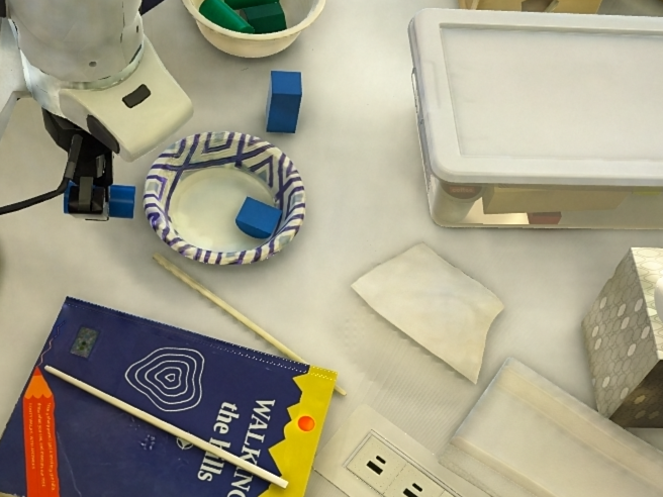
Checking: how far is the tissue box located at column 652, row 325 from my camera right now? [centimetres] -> 92.1
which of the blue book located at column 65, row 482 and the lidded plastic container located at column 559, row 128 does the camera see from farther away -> lidded plastic container
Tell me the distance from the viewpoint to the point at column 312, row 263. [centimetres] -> 106.4
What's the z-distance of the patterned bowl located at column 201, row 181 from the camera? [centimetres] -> 109.3
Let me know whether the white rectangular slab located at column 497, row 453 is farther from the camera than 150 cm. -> No
